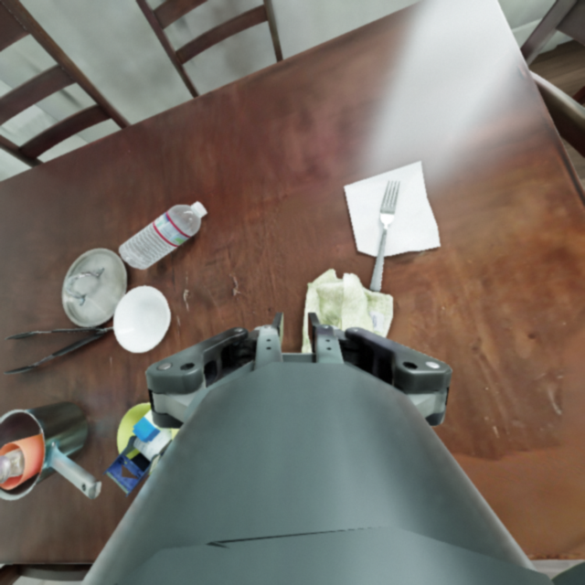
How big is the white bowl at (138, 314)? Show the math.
Physical size ≈ 13.5 cm
Edge pixels: (126, 349), (156, 289)
Size in the image = sqrt((156 - 126)^2 + (349 - 289)^2) = 67 px
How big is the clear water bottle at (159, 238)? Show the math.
Physical size ≈ 17.8 cm
Edge pixels: (127, 262), (196, 211)
Size in the image = sqrt((196 - 127)^2 + (262 - 211)^2) = 86 px
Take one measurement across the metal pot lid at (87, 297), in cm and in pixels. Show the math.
Physical size ≈ 19.1 cm
Edge pixels: (74, 322), (113, 252)
Size in the image = sqrt((113 - 74)^2 + (322 - 252)^2) = 80 px
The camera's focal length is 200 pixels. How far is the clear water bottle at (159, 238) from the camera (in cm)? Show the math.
Depth = focal length * physical size / size in the image = 200 * 17.8 / 86 = 41.4 cm
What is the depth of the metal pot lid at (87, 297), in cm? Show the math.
Depth = focal length * physical size / size in the image = 200 * 19.1 / 80 = 47.8 cm
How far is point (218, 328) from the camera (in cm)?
42.4
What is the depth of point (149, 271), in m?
0.477
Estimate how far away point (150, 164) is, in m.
0.518
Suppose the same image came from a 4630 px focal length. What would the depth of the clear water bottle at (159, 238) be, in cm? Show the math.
Depth = focal length * physical size / size in the image = 4630 * 17.8 / 86 = 958.3 cm
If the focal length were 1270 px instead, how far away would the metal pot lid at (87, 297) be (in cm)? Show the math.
Depth = focal length * physical size / size in the image = 1270 * 19.1 / 80 = 303.2 cm
